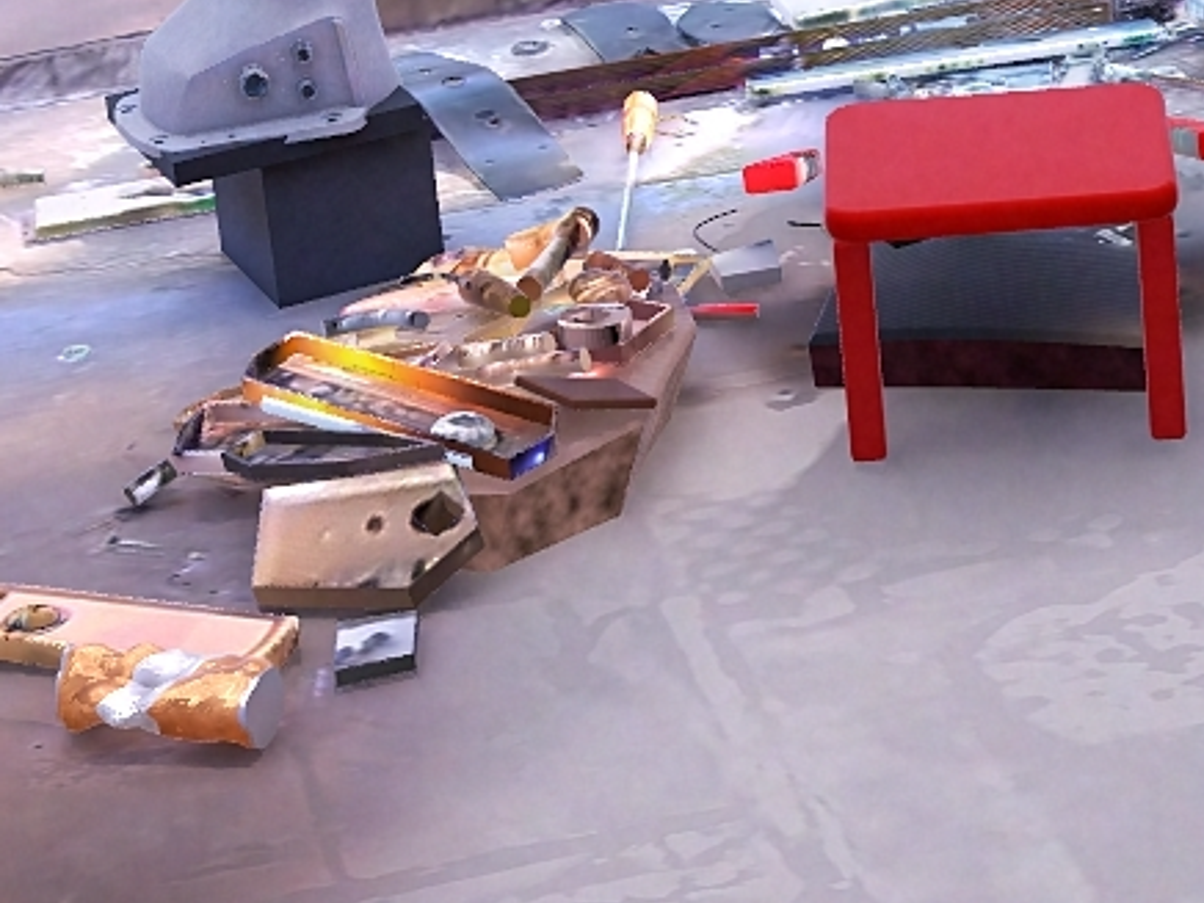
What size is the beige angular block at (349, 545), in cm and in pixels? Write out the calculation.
Actual size ~ 15.8 cm
Opposite edges: (254, 558), (480, 528)
Apparent size = sqrt((480 - 254)**2 + (558 - 528)**2) = 228 px
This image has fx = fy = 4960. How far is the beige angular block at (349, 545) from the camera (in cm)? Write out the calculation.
Depth = focal length * actual size / apparent size = 4960 * 15.8 / 228 = 343.7 cm
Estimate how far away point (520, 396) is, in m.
3.48
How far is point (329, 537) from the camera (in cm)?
339.5
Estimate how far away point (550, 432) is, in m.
3.44
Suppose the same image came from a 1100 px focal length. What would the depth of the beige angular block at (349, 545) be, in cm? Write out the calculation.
Depth = focal length * actual size / apparent size = 1100 * 15.8 / 228 = 76.2 cm
